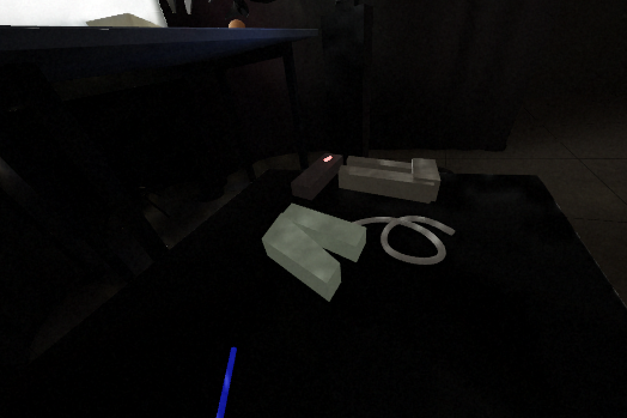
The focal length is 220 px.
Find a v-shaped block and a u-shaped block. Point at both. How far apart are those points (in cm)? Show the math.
V-shaped block: at (297, 240), depth ≈ 31.6 cm
U-shaped block: at (399, 182), depth ≈ 40.1 cm
Offset in the image plane ≈ 21.0 cm
Depth offset = 40.1 − 31.6 = 8.5 cm
Straight-line distance = √(offset in the image plane² + depth offset²) = √(21.0² + 8.5²) = 22.7 cm
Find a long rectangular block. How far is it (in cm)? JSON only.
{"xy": [321, 176], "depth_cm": 47.9}
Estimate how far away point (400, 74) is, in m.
1.383
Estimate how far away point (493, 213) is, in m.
0.342
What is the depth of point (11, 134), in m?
1.156
